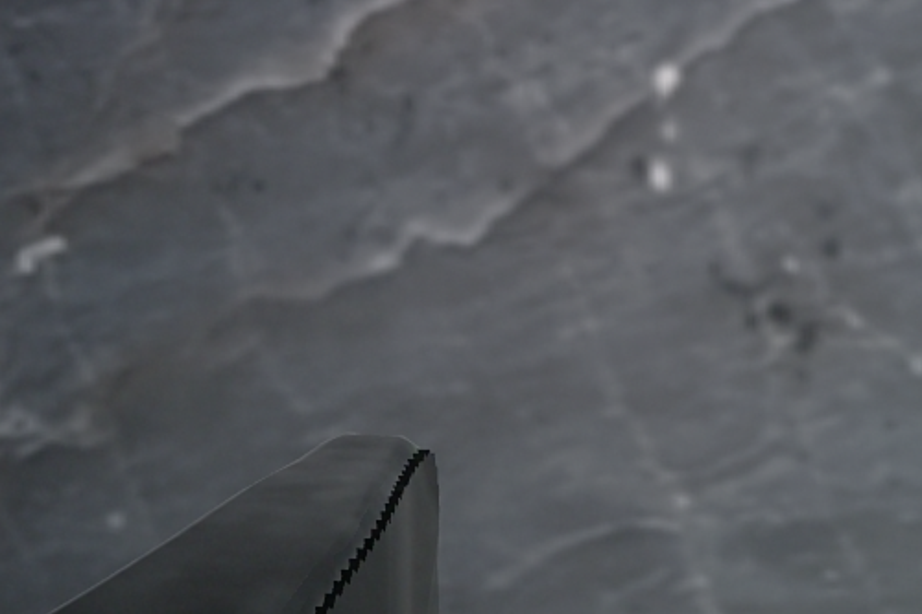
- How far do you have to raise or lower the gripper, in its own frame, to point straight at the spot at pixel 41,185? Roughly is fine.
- Down by 2 centimeters.
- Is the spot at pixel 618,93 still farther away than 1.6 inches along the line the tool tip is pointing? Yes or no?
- Yes.
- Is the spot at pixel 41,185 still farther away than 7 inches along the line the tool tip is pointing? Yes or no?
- No.
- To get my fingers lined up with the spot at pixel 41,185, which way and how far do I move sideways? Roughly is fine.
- Left by 6 centimeters.
